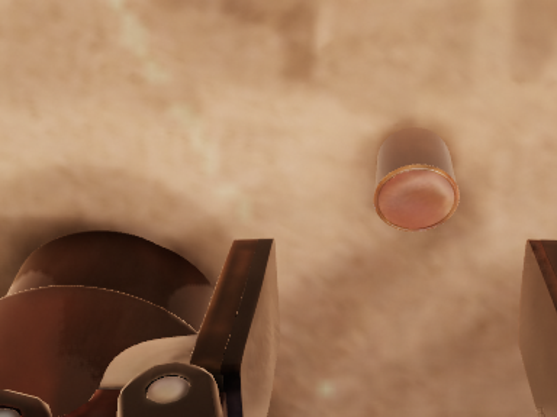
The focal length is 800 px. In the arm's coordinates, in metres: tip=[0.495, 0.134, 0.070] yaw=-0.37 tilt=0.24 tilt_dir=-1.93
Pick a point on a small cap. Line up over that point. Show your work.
Small cap: at (425, 168)
Going straight down, the gripper lands at: (390, 96)
Gap right in the image ≈ 0.008 m
Gap up in the image ≈ -0.009 m
Image right, in the arm's axes = (cos(yaw), sin(yaw)) = (cos(-0.37), sin(-0.37)) = (0.932, -0.362)
Image up, in the arm's axes = (-sin(yaw), cos(yaw)) = (0.362, 0.932)
Move = gap right * image right + gap up * image up = 0.008 * (0.932, -0.362) + (-0.009) * (0.362, 0.932) = (0.004, -0.011) m
Target = tip + move = (0.495, 0.134) + (0.004, -0.011) = (0.499, 0.123) m
Length of the move = sqrt(0.004^2 + (-0.011)^2) = 0.012 m
Lined up already (within 0.02 m)? 0.012 < 0.02, so yes
